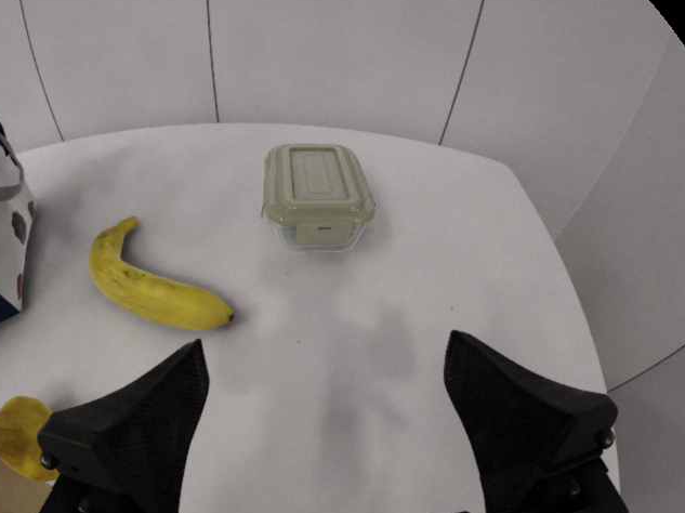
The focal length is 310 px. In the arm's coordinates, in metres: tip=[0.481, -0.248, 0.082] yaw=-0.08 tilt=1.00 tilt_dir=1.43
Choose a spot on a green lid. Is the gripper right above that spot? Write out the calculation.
Green lid: pixel (315, 199)
Where the gripper would land: (310, 418)
Error right in the picture ≈ 0.002 m
Error up in the picture ≈ 0.171 m
Picture right, in the arm's axes = (cos(yaw), sin(yaw)) = (cos(-0.08), sin(-0.08)) = (0.997, -0.080)
Picture up, in the arm's axes = (-sin(yaw), cos(yaw)) = (0.080, 0.997)
Move = error right · picture right + error up · picture up = 0.002 · (0.997, -0.080) + 0.171 · (0.080, 0.997) = (0.016, 0.170) m
New position = tip + move = (0.481, -0.248) + (0.016, 0.170) = (0.497, -0.078) m
Length of the move = √(0.016² + 0.170²) = 0.171 m
Lined up (within 0.02 m)? 0.171 ≥ 0.02, so no
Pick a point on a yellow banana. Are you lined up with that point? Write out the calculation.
Yellow banana: pixel (142, 298)
Where the gripper would land: (310, 418)
Error right in the picture ≈ -0.141 m
Error up in the picture ≈ 0.082 m
Picture right, in the arm's axes = (cos(yaw), sin(yaw)) = (cos(-0.08), sin(-0.08)) = (0.997, -0.080)
Picture up, in the arm's axes = (-sin(yaw), cos(yaw)) = (0.080, 0.997)
Move = error right · picture right + error up · picture up = -0.141 · (0.997, -0.080) + 0.082 · (0.080, 0.997) = (-0.134, 0.093) m
New position = tip + move = (0.481, -0.248) + (-0.134, 0.093) = (0.347, -0.155) m
Length of the move = √((-0.134)² + 0.093²) = 0.163 m
Lined up (within 0.02 m)? 0.163 ≥ 0.02, so no
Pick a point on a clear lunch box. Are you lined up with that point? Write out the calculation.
Clear lunch box: pixel (287, 237)
Where the gripper would land: (310, 418)
Error right in the picture ≈ -0.022 m
Error up in the picture ≈ 0.154 m
Picture right, in the arm's axes = (cos(yaw), sin(yaw)) = (cos(-0.08), sin(-0.08)) = (0.997, -0.080)
Picture up, in the arm's axes = (-sin(yaw), cos(yaw)) = (0.080, 0.997)
Move = error right · picture right + error up · picture up = -0.022 · (0.997, -0.080) + 0.154 · (0.080, 0.997) = (-0.010, 0.155) m
New position = tip + move = (0.481, -0.248) + (-0.010, 0.155) = (0.471, -0.093) m
Length of the move = √((-0.010)² + 0.155²) = 0.155 m
Lined up (within 0.02 m)? 0.155 ≥ 0.02, so no
